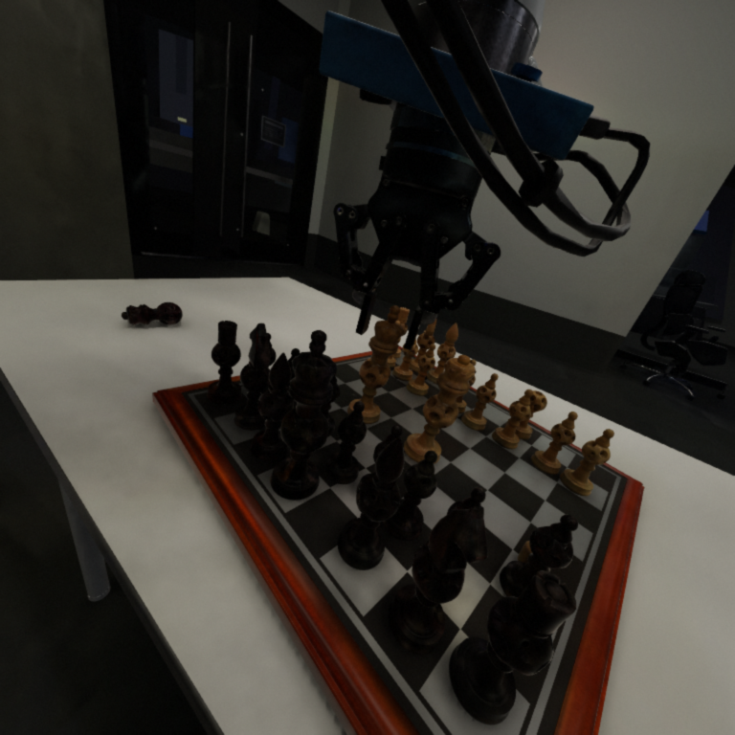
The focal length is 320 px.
The spot at pixel column 501, row 391 — depth in centimeters? Roughly is fine. Digits only.
53
Check if the spot at pixel column 161, row 698 is closer to camera than the spot at pixel column 412, row 539.
No
Distance of the spot at pixel column 546, row 133 from the lens in centimeters? Roughly is fine. Digits only.
15
Farther one, the spot at pixel column 560, row 441 or the spot at pixel column 135, row 556?
spot at pixel column 560, row 441
Please tell me the depth of the spot at pixel column 573, row 484 as seen from the camera. In centimeters, please. Roughly is fine. Digits only.
30
Estimate the distance that separates the spot at pixel column 135, row 556 and the spot at pixel column 161, row 698. In centimeters, please. Roughly is fine. Digits only.
76
